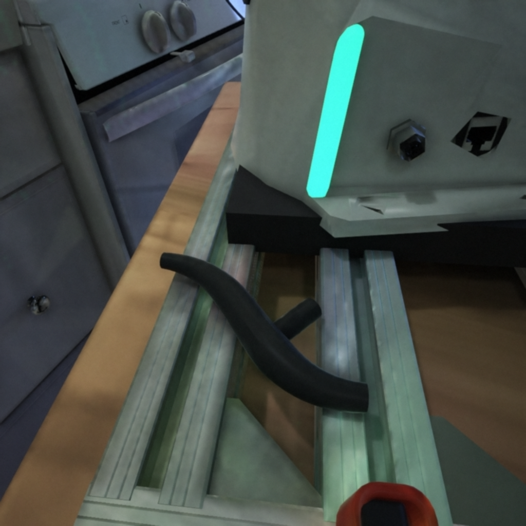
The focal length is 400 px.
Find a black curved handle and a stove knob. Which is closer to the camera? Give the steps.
Black curved handle: pixel (270, 343), depth ≈ 14.7 cm
Stove knob: pixel (184, 27), depth ≈ 64.2 cm
Depths: 14.7 < 64.2
Closer: black curved handle
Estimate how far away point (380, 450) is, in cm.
14.3
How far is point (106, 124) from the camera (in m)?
0.563
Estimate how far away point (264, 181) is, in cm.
22.3
